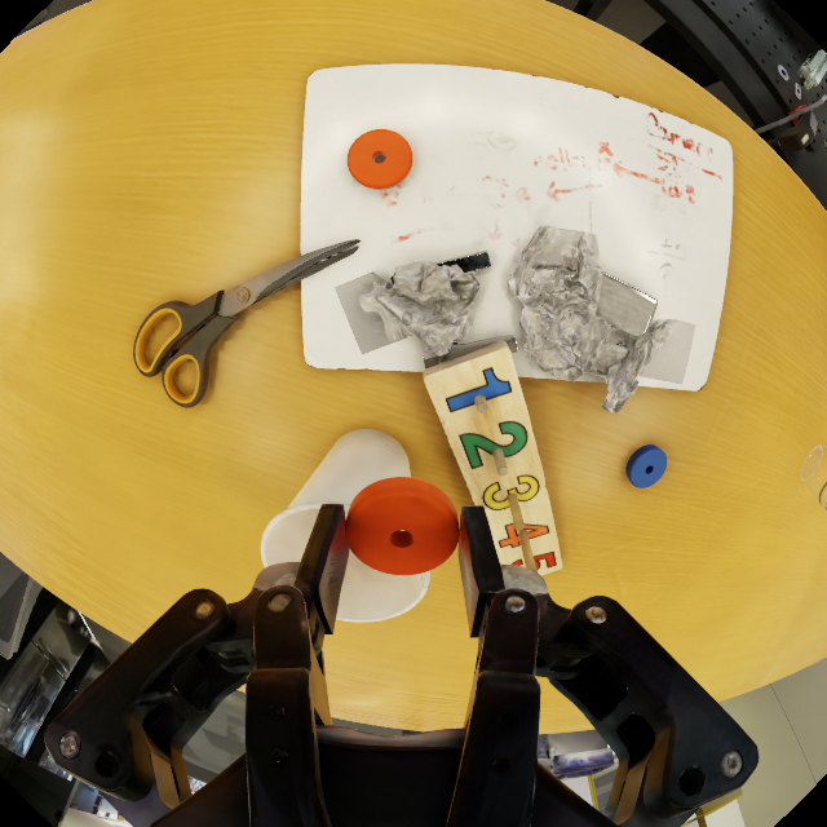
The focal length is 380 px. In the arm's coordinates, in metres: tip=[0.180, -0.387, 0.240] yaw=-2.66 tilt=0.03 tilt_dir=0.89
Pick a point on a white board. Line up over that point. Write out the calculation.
White board: at (618, 195)
Where the gripper would land: (414, 385)
Gap right in the picture ≈ 0.129 m
Gap up in the picture ≈ 0.134 m
Picture right, in the arm's axes = (cos(yaw), sin(yaw)) = (cos(-2.66), sin(-2.66)) = (-0.886, -0.463)
Picture up, in the arm's axes = (-sin(yaw), cos(yaw)) = (0.463, -0.886)
Move = gap right × picture right + gap up × picture up = 0.129 × (-0.886, -0.463) + 0.134 × (0.463, -0.886) = (-0.052, -0.178) m
Target = tip + move = (0.180, -0.387) + (-0.052, -0.178) = (0.128, -0.565) m
Distance to move = √((-0.052)² + (-0.178)²) = 0.185 m
Lined up before moving (within 0.02 m)? 0.185 ≥ 0.02, so no
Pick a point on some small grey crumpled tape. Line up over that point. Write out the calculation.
Small grey crumpled tape: at (423, 312)
Where the gripper would land: (414, 385)
Gap right in the picture ≈ 0.005 m
Gap up in the picture ≈ 0.051 m
Picture right, in the arm's axes = (cos(yaw), sin(yaw)) = (cos(-2.66), sin(-2.66)) = (-0.886, -0.463)
Picture up, in the arm's axes = (-sin(yaw), cos(yaw)) = (0.463, -0.886)
Move = gap right × picture right + gap up × picture up = 0.005 × (-0.886, -0.463) + 0.051 × (0.463, -0.886) = (0.019, -0.048) m
Target = tip + move = (0.180, -0.387) + (0.019, -0.048) = (0.199, -0.435) m
Distance to move = √(0.019² + (-0.048)²) = 0.052 m
Lined up before moving (within 0.02 m)? 0.052 ≥ 0.02, so no
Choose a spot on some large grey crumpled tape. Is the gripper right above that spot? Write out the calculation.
Large grey crumpled tape: at (544, 301)
Where the gripper would land: (414, 385)
Gap right in the picture ≈ 0.080 m
Gap up in the picture ≈ 0.060 m
Picture right, in the arm's axes = (cos(yaw), sin(yaw)) = (cos(-2.66), sin(-2.66)) = (-0.886, -0.463)
Picture up, in the arm's axes = (-sin(yaw), cos(yaw)) = (0.463, -0.886)
Move = gap right × picture right + gap up × picture up = 0.080 × (-0.886, -0.463) + 0.060 × (0.463, -0.886) = (-0.043, -0.090) m
Target = tip + move = (0.180, -0.387) + (-0.043, -0.090) = (0.137, -0.477) m
Distance to move = √((-0.043)² + (-0.090)²) = 0.100 m
Lined up (within 0.02 m)? 0.100 ≥ 0.02, so no
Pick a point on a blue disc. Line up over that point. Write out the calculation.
Blue disc: at (645, 473)
Where the gripper would land: (414, 385)
Gap right in the picture ≈ 0.188 m
Gap up in the picture ≈ -0.066 m
Picture right, in the arm's axes = (cos(yaw), sin(yaw)) = (cos(-2.66), sin(-2.66)) = (-0.886, -0.463)
Picture up, in the arm's axes = (-sin(yaw), cos(yaw)) = (0.463, -0.886)
Move = gap right × picture right + gap up × picture up = 0.188 × (-0.886, -0.463) + (-0.066) × (0.463, -0.886) = (-0.197, -0.029) m
Target = tip + move = (0.180, -0.387) + (-0.197, -0.029) = (-0.017, -0.416) m
Distance to move = √((-0.197)² + (-0.029)²) = 0.199 m
Lined up before moving (within 0.02 m)? 0.199 ≥ 0.02, so no
